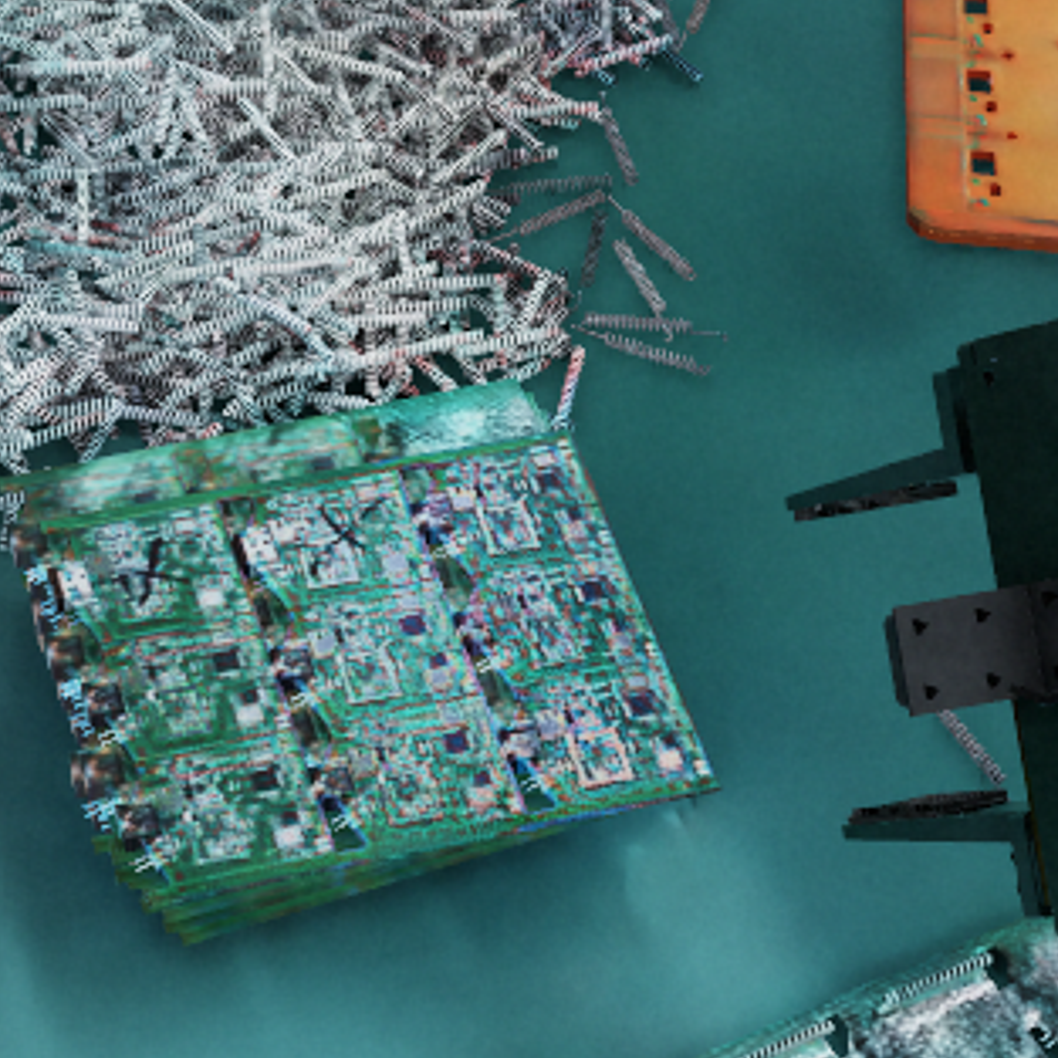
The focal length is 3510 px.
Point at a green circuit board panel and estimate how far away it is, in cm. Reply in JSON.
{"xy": [400, 420], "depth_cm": 118.9}
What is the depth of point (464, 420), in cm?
119.2
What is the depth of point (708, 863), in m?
1.158
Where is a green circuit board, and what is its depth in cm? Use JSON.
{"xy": [204, 741], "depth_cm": 108.6}
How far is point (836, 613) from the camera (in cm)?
123.5
